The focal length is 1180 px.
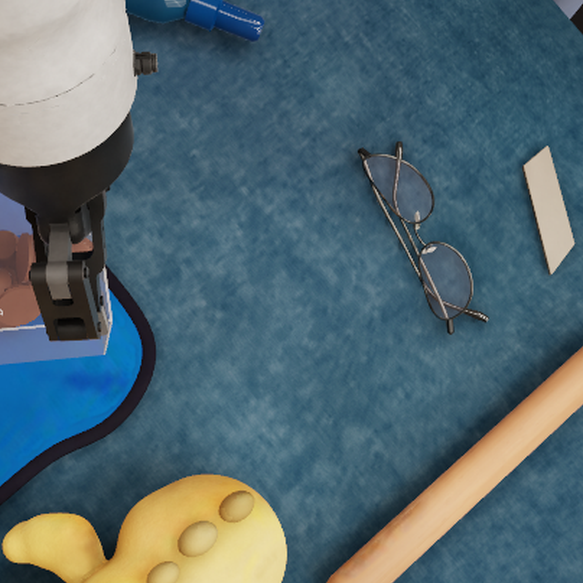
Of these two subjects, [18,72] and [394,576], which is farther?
[394,576]

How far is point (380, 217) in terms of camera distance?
79.9 centimetres

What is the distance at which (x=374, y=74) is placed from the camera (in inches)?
32.71

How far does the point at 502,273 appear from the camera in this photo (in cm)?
80.5

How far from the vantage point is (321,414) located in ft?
2.464

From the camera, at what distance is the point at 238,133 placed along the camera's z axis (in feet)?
2.616

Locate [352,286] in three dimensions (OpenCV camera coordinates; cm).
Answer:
(4.0, -0.3, 78.1)

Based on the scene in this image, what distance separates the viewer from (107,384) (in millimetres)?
727

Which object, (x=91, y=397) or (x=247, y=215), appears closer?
(x=91, y=397)

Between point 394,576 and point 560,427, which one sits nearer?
point 394,576

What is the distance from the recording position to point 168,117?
791 mm

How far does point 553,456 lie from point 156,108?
34.8cm

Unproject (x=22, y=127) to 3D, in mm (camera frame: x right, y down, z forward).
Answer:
(-109, -66, 477)

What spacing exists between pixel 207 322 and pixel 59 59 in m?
0.322

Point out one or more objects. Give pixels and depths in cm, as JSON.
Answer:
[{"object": "beige slab", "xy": [541, 205], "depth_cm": 82.1}, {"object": "eyeglasses", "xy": [411, 207], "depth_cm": 78.4}, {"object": "yellow animal toy", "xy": [181, 550], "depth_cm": 61.4}, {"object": "light tan wooden rod", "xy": [355, 580], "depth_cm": 69.6}]

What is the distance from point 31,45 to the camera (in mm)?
439

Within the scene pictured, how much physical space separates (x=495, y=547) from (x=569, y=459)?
0.078 meters

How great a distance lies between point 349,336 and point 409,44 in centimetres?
22.4
